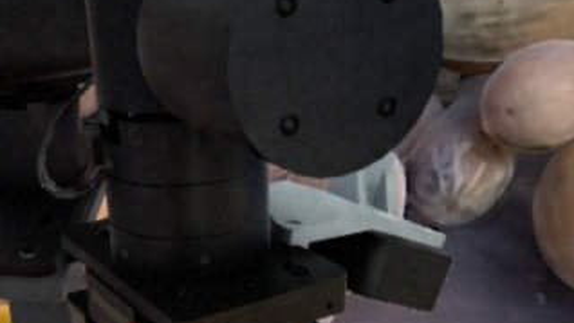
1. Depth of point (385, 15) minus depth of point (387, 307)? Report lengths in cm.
-80.6
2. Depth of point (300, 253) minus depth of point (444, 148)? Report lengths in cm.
-82.9
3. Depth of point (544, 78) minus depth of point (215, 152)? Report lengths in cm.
81.5
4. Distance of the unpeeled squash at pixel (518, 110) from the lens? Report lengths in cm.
108.8
